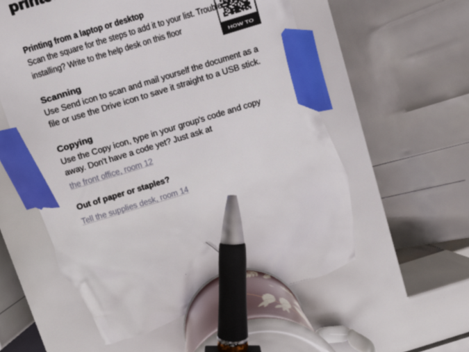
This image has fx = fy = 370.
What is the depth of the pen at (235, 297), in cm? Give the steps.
Actual size: about 1.0 cm
Opposite edges: (218, 297), (246, 297)
Apparent size = 246 - 218 = 28 px
Distance = focal length * actual size / apparent size = 370 * 1.0 / 28 = 13.2 cm
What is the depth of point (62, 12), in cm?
25.3
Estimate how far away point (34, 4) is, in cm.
25.2
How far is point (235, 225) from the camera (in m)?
0.136
